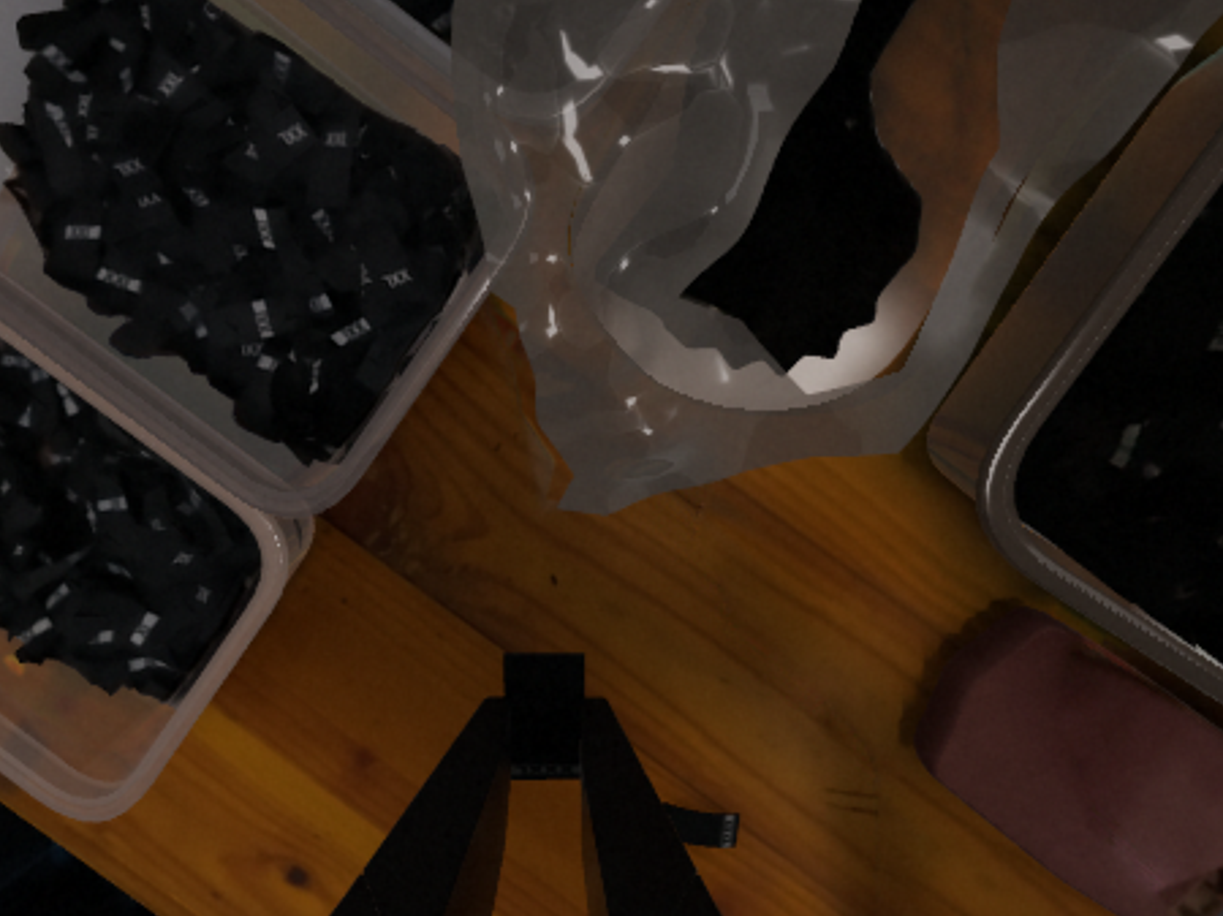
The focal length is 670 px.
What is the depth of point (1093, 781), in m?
0.202
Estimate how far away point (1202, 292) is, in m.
0.156
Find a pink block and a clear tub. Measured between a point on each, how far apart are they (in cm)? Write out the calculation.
Pink block: pixel (1042, 756), depth ≈ 20.1 cm
Clear tub: pixel (979, 433), depth ≈ 16.7 cm
Offset across the image ≈ 10.5 cm
Depth offset = 20.1 - 16.7 = 3.4 cm
Straight-line distance = √(offset across the image² + depth offset²) = √(10.5² + 3.4²) = 11.0 cm
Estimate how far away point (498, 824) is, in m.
0.094
